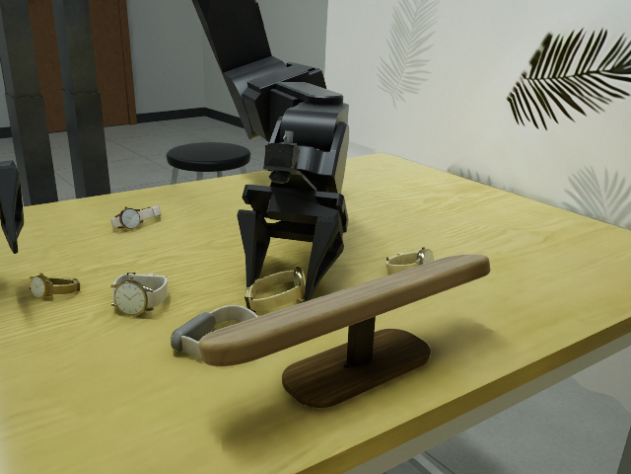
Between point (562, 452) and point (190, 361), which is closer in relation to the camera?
point (190, 361)

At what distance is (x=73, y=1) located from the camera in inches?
36.95

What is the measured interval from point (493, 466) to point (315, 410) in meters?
1.136

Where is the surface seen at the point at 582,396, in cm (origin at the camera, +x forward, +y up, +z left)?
(164.6, -44.6, -74.6)

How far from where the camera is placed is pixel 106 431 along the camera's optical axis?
0.388 meters

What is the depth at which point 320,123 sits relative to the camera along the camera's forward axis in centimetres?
60.1

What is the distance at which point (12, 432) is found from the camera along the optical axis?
15.12 inches

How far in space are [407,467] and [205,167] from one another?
124.8 cm

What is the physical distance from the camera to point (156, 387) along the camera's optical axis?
1.422 feet

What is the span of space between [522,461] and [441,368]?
1.102 meters

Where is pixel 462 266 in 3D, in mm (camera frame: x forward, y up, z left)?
(469, -23, -118)

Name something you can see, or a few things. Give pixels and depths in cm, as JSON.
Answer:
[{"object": "brown wooden watch stand", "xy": [359, 313], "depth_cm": 40.5}, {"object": "white strap watch", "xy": [127, 296], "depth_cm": 52.3}, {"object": "small watch", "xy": [56, 284], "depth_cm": 55.1}]

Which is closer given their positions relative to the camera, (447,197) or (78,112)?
(447,197)

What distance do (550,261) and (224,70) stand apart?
0.559 meters

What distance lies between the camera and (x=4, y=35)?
89.8cm

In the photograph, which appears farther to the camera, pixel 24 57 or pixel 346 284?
pixel 24 57

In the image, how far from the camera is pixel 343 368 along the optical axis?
17.82 inches

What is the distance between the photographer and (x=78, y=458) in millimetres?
364
